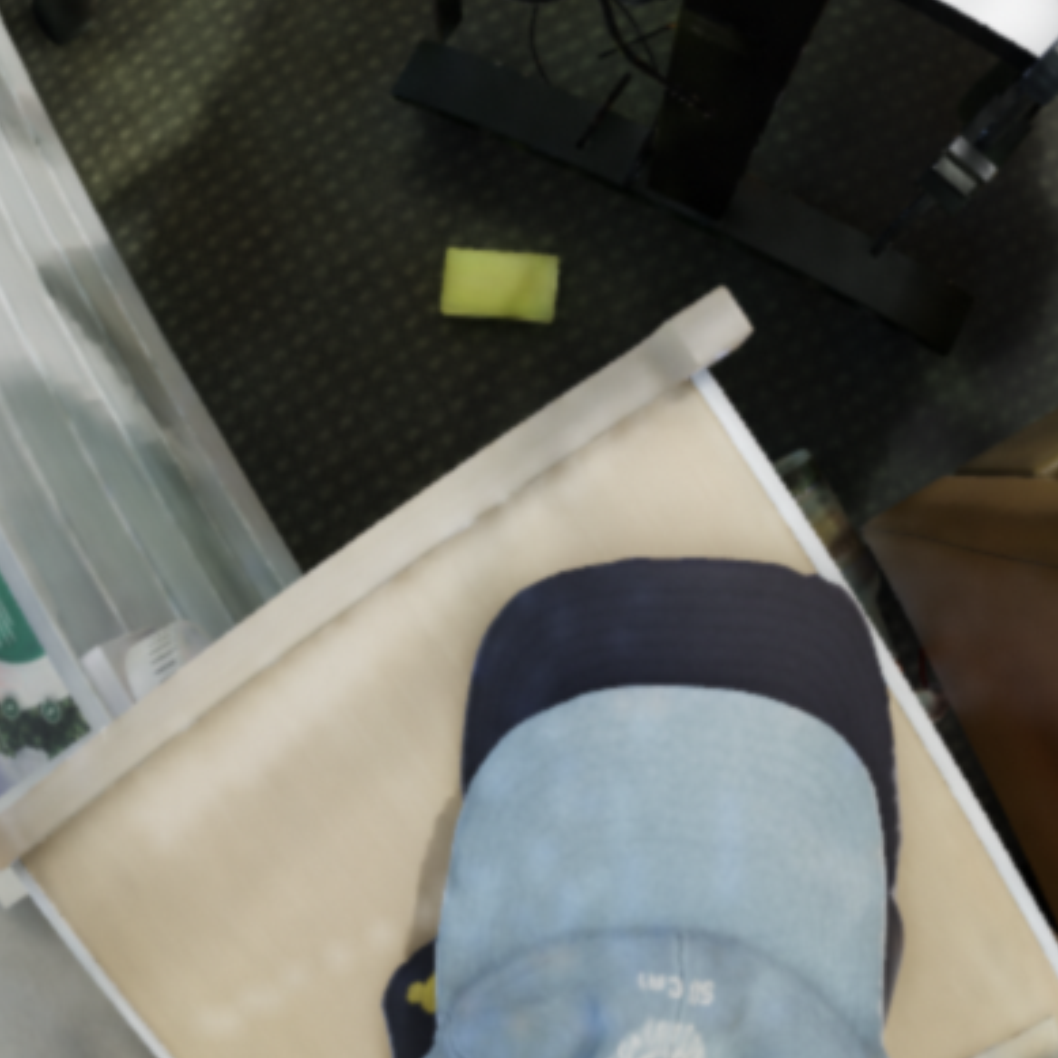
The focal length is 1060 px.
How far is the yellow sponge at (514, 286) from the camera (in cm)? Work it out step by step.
True size ≈ 11.5 cm
Opposite edges: (443, 281), (556, 289)
Size in pixels = √((556 - 443)² + (289 - 281)²) = 113 px
Distance from the camera = focal length × true size / size in pixels = 1060 × 11.5 / 113 = 107.9 cm
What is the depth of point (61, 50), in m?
0.978
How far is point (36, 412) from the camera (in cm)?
55.6
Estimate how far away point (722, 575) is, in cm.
36.1
